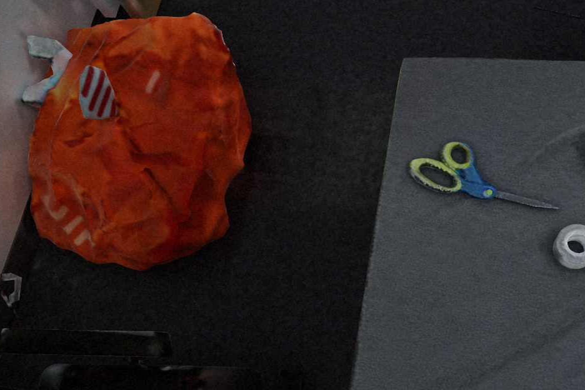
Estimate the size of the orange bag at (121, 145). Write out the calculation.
Actual span ≈ 64.0 cm
Endpoints: (28, 154), (250, 134)
Span in the image = √((250 − 28)² + (154 − 134)²) = 223 px
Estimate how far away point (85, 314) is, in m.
1.627
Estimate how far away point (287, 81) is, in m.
1.772
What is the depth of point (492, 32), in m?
1.701
